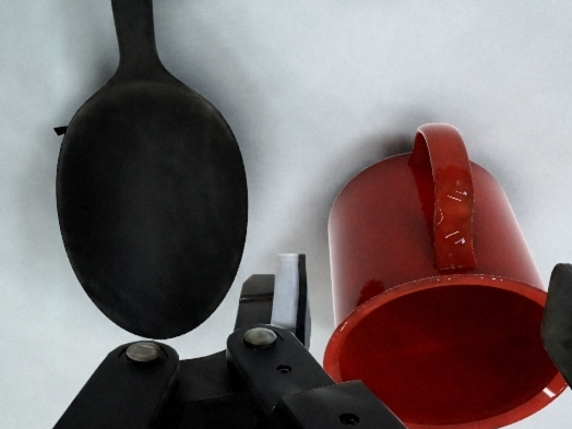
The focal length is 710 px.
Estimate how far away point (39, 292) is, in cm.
34.7
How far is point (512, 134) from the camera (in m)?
0.28
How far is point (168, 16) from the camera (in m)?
0.25
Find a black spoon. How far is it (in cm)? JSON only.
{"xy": [156, 219], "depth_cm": 29.9}
